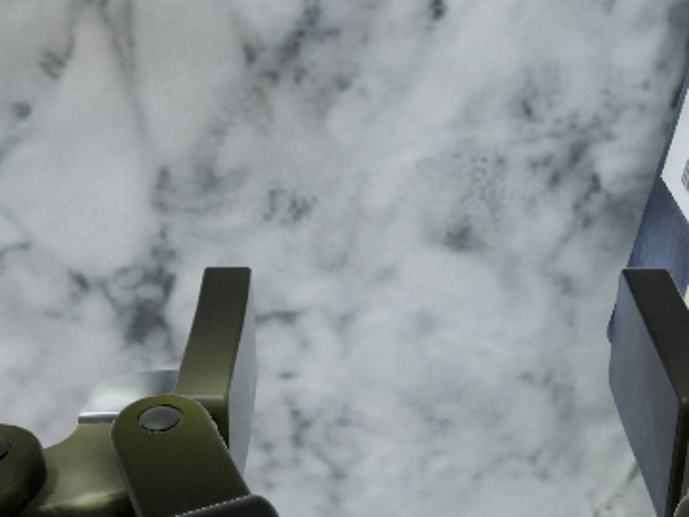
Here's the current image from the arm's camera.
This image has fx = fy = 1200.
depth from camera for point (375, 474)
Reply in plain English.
Point (375, 474) is at a depth of 39.7 centimetres.
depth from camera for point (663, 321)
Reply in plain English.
Point (663, 321) is at a depth of 16.7 centimetres.
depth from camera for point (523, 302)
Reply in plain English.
Point (523, 302) is at a depth of 36.9 centimetres.
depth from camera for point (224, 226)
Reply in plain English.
Point (224, 226) is at a depth of 35.7 centimetres.
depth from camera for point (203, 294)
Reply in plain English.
Point (203, 294) is at a depth of 17.3 centimetres.
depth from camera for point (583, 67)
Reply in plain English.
Point (583, 67) is at a depth of 33.6 centimetres.
